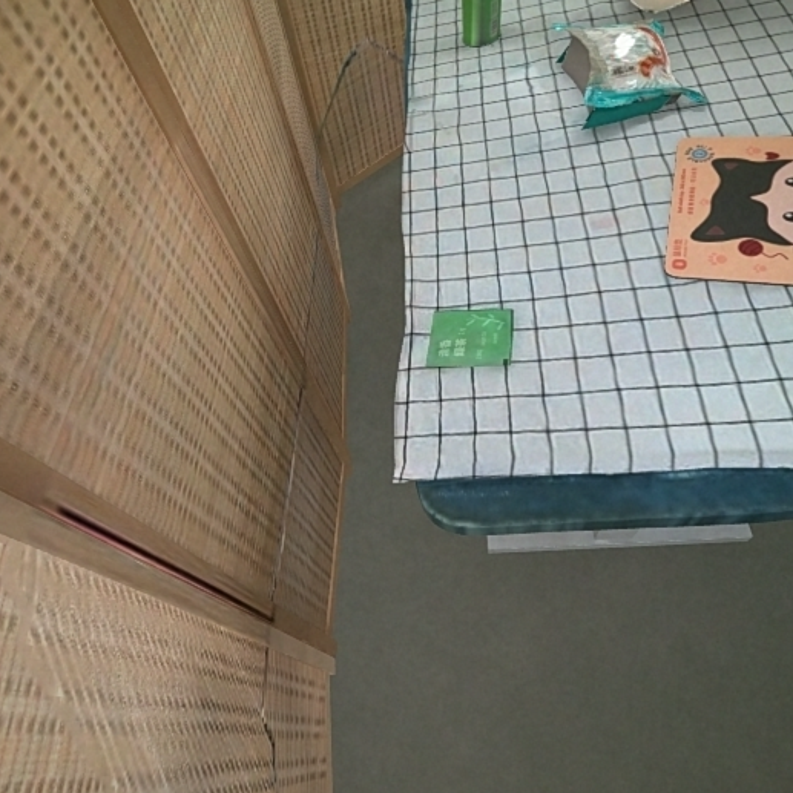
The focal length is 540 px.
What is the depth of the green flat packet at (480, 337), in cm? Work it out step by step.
Physical size ≈ 9.9 cm
Edges: (429, 337), (511, 337)
Size in the image = 511 - 429 = 82 px
Distance = focal length * physical size / size in the image = 540 * 9.9 / 82 = 65.2 cm
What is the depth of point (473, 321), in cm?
66.4
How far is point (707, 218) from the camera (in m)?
0.663
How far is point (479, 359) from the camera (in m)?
0.635
